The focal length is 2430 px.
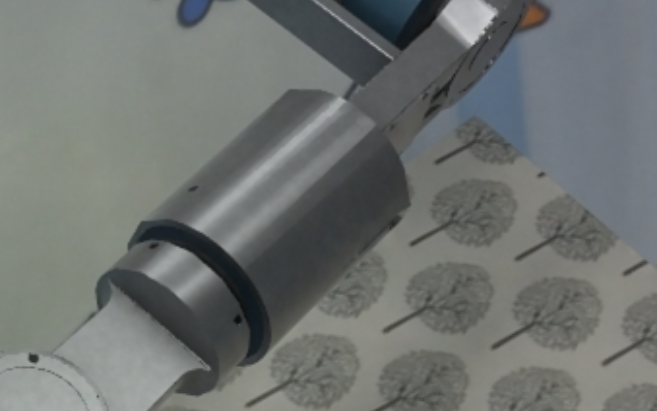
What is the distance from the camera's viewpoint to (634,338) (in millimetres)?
1363

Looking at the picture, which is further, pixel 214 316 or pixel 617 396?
pixel 617 396

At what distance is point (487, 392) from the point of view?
1351 mm

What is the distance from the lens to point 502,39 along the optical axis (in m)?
1.07

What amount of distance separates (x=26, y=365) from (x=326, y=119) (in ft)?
0.58

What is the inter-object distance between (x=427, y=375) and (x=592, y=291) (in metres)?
0.11

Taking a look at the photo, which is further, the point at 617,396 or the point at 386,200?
the point at 617,396

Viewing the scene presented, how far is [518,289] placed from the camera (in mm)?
1396

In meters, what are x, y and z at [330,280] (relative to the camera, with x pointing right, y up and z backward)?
(0.001, -0.029, -0.959)

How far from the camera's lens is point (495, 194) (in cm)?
144.5

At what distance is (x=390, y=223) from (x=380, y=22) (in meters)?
0.10

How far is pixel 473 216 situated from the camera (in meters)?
1.44

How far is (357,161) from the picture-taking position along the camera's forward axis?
37.90 inches

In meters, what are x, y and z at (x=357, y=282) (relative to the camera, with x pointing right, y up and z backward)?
(0.017, -0.045, -1.414)

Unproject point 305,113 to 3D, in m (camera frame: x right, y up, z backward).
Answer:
(-0.009, 0.037, -0.971)

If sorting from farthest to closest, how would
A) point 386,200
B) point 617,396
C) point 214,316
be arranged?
point 617,396 → point 386,200 → point 214,316

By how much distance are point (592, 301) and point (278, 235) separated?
48.4 cm

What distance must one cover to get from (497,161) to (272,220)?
543 mm

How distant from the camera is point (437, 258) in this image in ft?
4.65

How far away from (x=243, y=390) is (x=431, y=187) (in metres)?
0.18

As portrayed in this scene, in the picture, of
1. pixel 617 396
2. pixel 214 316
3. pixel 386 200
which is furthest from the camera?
pixel 617 396

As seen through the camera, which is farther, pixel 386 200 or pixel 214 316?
pixel 386 200

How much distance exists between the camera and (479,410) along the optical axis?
1344 mm
